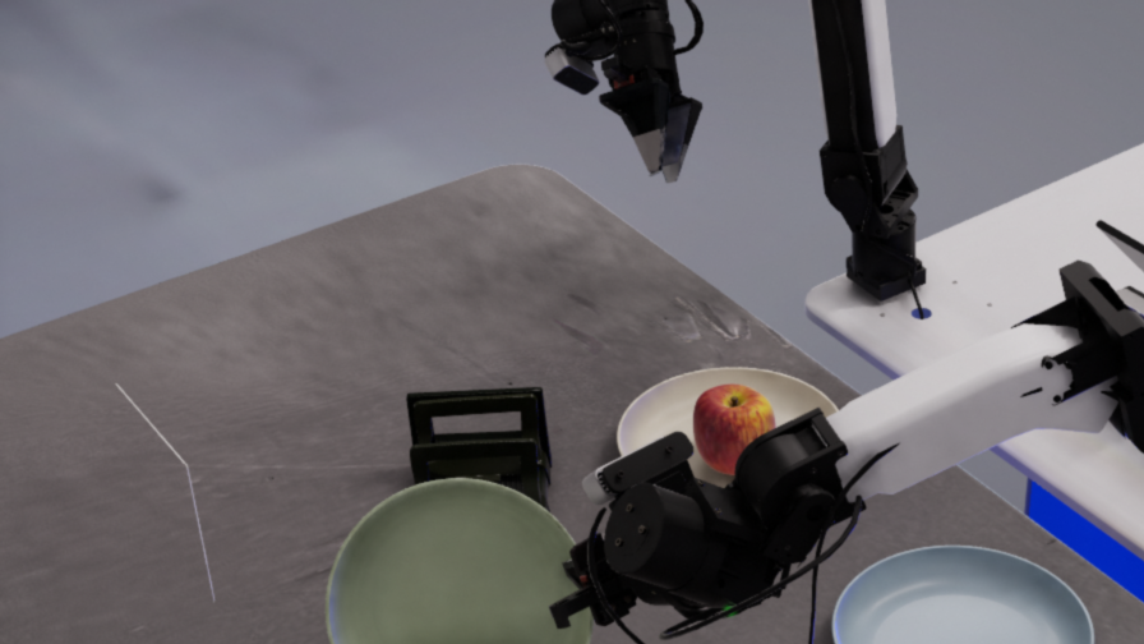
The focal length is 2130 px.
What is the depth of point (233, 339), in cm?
202.2
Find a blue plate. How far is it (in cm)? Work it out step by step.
Pixel: (895, 628)
Edges: (832, 636), (1094, 636)
Size in pixels = 1094 - 832 = 262 px
Actual size: about 19.8 cm
Distance from the camera = focal length * actual size / size in pixels = 2130 * 19.8 / 262 = 161.0 cm
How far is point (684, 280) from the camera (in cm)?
208.1
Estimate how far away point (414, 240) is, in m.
2.16
